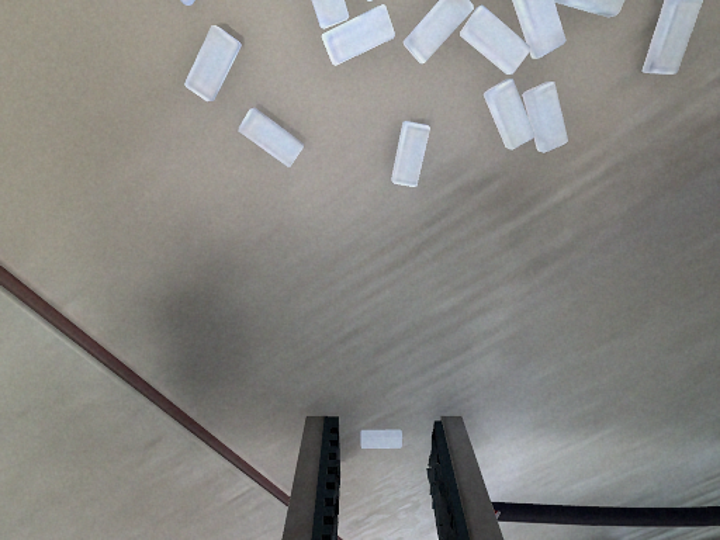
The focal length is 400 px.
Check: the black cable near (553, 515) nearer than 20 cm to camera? yes
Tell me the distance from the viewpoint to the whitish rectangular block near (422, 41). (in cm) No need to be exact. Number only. 7
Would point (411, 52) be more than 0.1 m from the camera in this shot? no
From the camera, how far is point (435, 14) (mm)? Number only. 72
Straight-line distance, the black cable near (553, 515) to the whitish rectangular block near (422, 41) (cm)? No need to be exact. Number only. 14
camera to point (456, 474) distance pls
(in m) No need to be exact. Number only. 0.10
